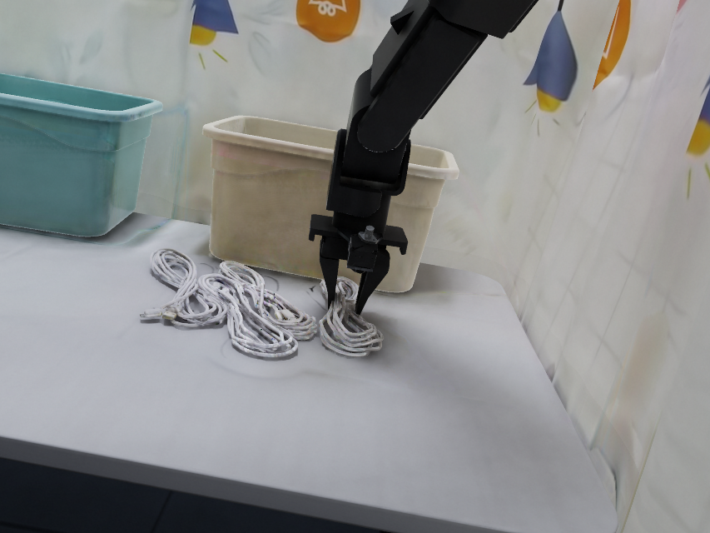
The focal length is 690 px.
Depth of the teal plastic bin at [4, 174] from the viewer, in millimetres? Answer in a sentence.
In camera coordinates, the teal plastic bin at [4, 174] has a depth of 832 mm.
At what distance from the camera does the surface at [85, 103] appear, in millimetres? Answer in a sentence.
The range from the camera to the surface at [85, 103] is 995 mm.
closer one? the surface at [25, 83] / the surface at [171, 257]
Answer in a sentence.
Comparing the surface at [25, 83] and the surface at [171, 257], the smaller distance from the camera belongs to the surface at [171, 257].
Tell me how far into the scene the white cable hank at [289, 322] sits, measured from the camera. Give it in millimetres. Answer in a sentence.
The white cable hank at [289, 322] has a depth from the camera of 685 mm.
